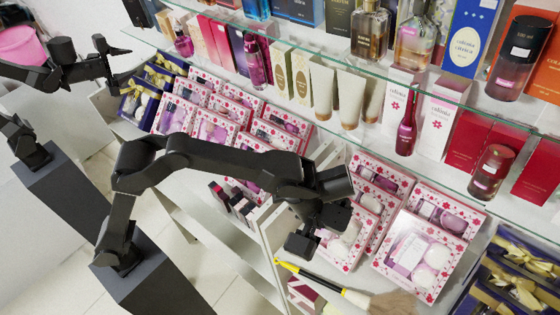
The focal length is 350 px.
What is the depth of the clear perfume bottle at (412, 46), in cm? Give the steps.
True span ≈ 9.6 cm
Opposite edges: (408, 69), (420, 15)
Span in pixels = √((420 − 408)² + (69 − 15)²) = 55 px
Distance from the camera = focal length × true span ÷ span in pixels = 350 × 9.6 ÷ 55 = 61.1 cm
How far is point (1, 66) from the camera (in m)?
0.880
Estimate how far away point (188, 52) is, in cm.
111.6
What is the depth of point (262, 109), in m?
1.161
